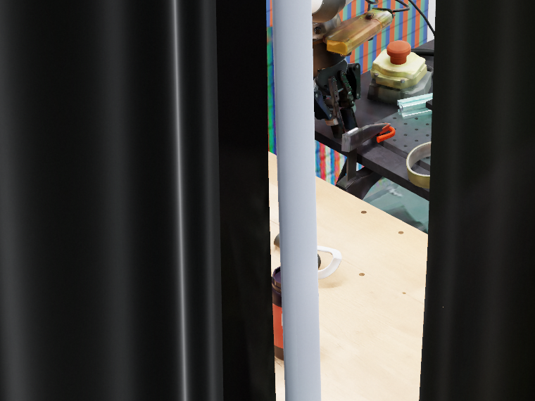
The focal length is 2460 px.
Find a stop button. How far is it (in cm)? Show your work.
Position in the image: (404, 75)
Edges: (371, 69), (431, 76)
Size in pixels = sqrt((431 - 371)**2 + (76 - 69)**2) = 60 px
Actual size ~ 10.5 cm
Depth = focal length * actual size / size in pixels = 2460 * 10.5 / 60 = 430.5 cm
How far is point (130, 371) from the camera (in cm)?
239.2
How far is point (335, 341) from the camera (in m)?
3.525
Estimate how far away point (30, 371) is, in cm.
212.4
